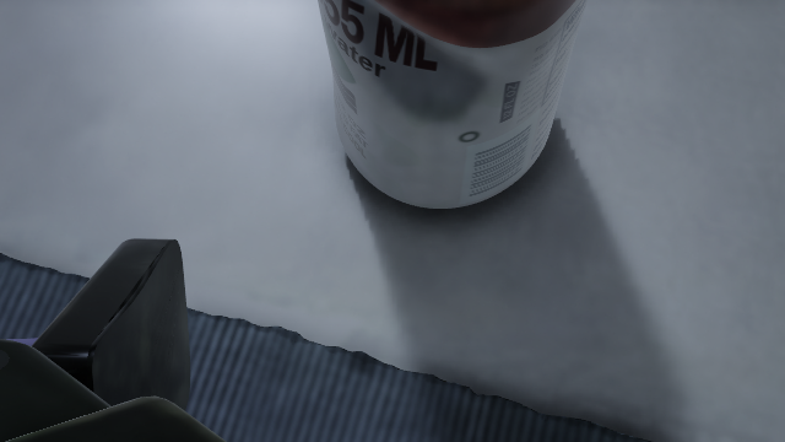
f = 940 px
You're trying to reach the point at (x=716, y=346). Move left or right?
right
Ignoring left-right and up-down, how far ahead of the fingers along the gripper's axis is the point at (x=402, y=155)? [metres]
0.117 m
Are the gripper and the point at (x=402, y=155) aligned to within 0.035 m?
yes
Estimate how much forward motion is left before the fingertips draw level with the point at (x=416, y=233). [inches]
5.7 in
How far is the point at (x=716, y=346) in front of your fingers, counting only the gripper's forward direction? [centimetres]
12.1 cm
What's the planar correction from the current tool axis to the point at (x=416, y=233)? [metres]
left 0.009 m; down 0.036 m
